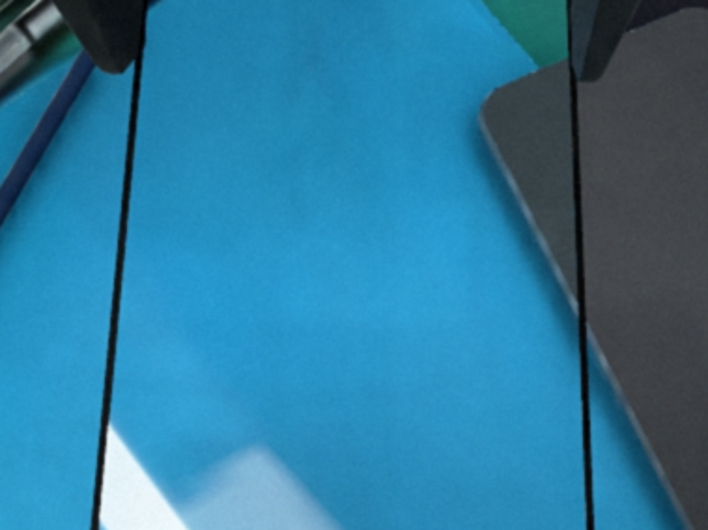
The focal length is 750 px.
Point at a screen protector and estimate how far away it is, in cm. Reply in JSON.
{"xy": [436, 527], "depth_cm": 10.6}
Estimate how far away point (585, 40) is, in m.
0.111
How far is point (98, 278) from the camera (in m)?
0.193
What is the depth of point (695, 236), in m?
0.188
